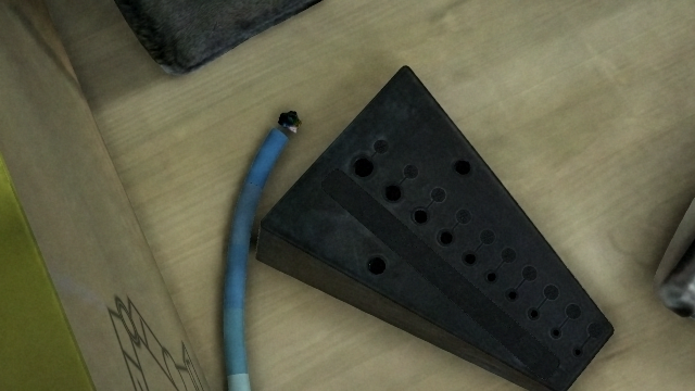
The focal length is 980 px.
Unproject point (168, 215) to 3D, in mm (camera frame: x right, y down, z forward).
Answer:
(-113, 13, 625)

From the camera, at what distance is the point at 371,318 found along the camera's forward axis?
594 millimetres

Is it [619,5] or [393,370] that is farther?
[619,5]

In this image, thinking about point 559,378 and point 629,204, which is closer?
point 559,378

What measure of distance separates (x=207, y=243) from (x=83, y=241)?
0.199m

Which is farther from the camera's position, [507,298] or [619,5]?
[619,5]

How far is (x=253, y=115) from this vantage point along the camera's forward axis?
64.0 centimetres

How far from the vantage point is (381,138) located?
580mm

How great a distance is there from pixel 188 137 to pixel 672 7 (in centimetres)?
32.5

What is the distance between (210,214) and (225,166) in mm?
33

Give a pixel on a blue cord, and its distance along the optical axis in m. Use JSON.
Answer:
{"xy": [240, 370], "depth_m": 0.580}

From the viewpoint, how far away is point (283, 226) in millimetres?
568

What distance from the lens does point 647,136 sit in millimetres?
613

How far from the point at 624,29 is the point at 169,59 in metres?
0.294

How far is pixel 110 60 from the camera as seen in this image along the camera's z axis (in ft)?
2.167

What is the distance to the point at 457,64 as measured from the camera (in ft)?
2.093

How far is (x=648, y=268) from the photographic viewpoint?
58.8 cm

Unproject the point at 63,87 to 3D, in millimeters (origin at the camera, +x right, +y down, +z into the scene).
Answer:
(-166, -63, 575)
